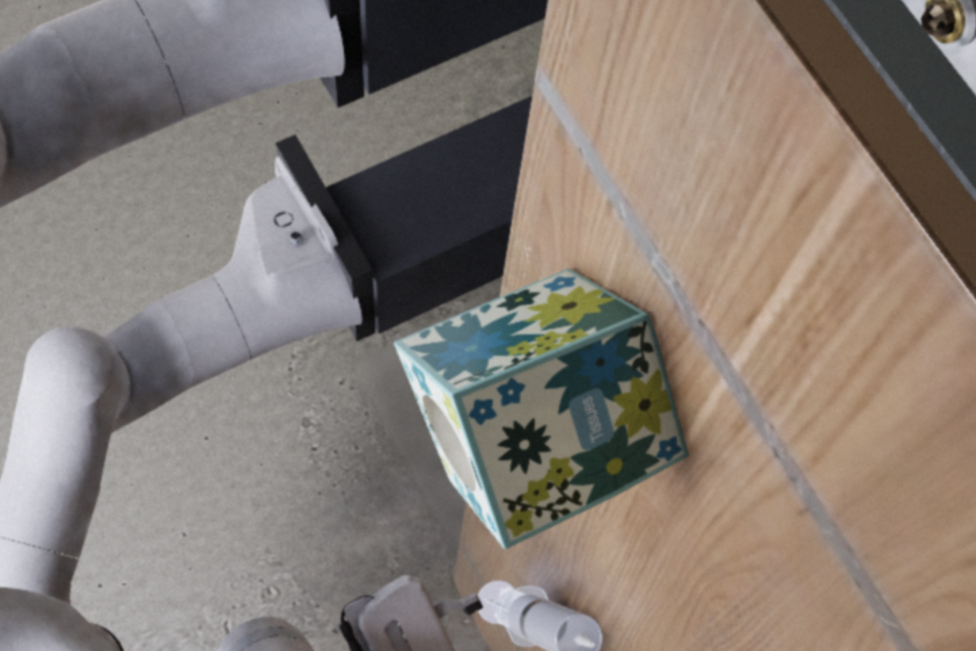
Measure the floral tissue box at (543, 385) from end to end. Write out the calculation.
Physical span: about 14.9 cm
Edge pixels: (505, 295), (595, 506)
Apparent span = sqrt((595 - 505)^2 + (506 - 295)^2) = 229 px
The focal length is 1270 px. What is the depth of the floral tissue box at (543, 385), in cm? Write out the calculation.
Distance = focal length * physical span / apparent span = 1270 * 14.9 / 229 = 82.6 cm
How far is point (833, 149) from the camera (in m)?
0.51
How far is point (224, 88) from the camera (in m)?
1.04
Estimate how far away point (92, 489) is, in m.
1.46
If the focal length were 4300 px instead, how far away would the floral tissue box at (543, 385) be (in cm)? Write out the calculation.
Distance = focal length * physical span / apparent span = 4300 * 14.9 / 229 = 279.8 cm
